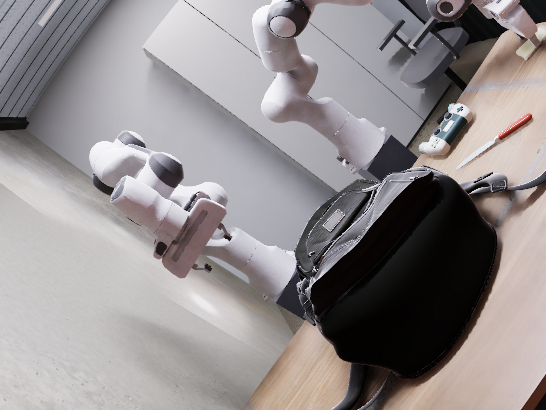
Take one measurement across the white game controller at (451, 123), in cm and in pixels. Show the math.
True size ≈ 15.2 cm
Opposite edges: (428, 154), (465, 106)
Size in pixels = √((465 - 428)² + (154 - 106)²) = 61 px
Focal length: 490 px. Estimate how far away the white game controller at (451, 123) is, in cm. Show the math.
Depth = focal length × true size / size in pixels = 490 × 15.2 / 61 = 122.1 cm
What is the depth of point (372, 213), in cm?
91.3
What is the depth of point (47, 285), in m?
1.463
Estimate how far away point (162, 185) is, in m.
1.127
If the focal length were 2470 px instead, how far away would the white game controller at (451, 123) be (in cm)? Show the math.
Depth = focal length × true size / size in pixels = 2470 × 15.2 / 61 = 615.5 cm
